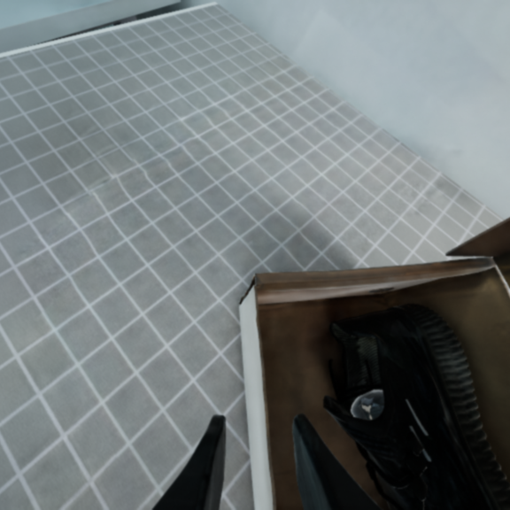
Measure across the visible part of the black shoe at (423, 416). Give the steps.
Real size ≈ 10.8 cm
Edges: (356, 442), (476, 396)
Apparent size = sqrt((476 - 356)^2 + (442 - 396)^2) = 129 px
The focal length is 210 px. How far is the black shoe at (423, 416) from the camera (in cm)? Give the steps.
Distance from the camera = focal length * real size / apparent size = 210 * 10.8 / 129 = 17.6 cm
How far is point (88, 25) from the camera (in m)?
0.481
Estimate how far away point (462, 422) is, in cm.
16.7
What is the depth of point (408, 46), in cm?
35.7
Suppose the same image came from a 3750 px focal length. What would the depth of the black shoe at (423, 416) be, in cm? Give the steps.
Distance from the camera = focal length * real size / apparent size = 3750 * 10.8 / 129 = 314.0 cm
